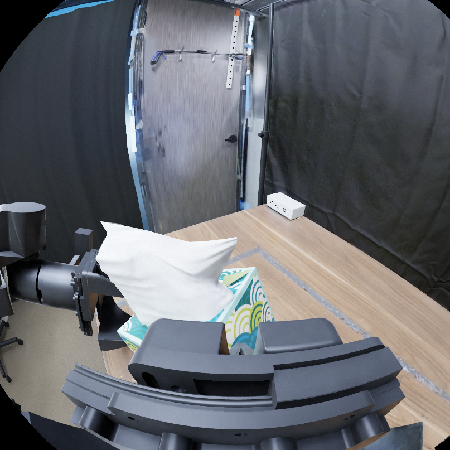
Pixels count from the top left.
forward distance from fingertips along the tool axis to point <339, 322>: 0.18 m
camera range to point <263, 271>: 0.49 m
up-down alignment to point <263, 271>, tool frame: 0.12 m down
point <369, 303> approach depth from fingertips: 0.22 m
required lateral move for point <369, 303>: right
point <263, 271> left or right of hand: right
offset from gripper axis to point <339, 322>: 0.21 m to the right / 0.17 m down
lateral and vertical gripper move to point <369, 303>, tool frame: 0.31 m to the right / 0.16 m down
